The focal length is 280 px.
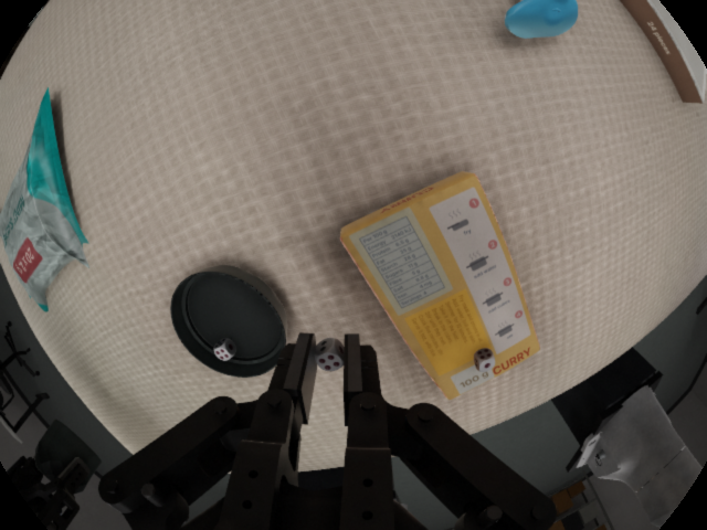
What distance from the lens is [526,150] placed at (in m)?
0.138

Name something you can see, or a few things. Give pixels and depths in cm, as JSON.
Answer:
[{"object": "white die", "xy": [326, 353], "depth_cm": 12.0}, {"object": "black dish", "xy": [227, 295], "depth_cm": 16.6}]

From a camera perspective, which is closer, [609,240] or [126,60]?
[126,60]

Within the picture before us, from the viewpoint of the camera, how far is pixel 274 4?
104 millimetres

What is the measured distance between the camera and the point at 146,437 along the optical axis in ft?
0.843

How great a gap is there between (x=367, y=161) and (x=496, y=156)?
0.077 metres

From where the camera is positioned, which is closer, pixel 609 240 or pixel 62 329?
pixel 609 240

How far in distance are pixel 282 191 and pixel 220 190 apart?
38 mm

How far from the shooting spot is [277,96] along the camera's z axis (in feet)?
0.418

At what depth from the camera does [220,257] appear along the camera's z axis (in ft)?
0.530

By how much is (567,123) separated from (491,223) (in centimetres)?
9.8

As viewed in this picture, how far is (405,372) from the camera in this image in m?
0.198

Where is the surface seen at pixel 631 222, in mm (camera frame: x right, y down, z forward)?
(240, -37, 153)

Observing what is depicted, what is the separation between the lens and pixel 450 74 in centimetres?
12.3

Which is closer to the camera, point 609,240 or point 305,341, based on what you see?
point 305,341

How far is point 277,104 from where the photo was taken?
5.08 inches

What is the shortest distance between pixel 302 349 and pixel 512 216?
144mm

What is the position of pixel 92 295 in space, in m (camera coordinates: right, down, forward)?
(-0.236, 0.027, 0.172)
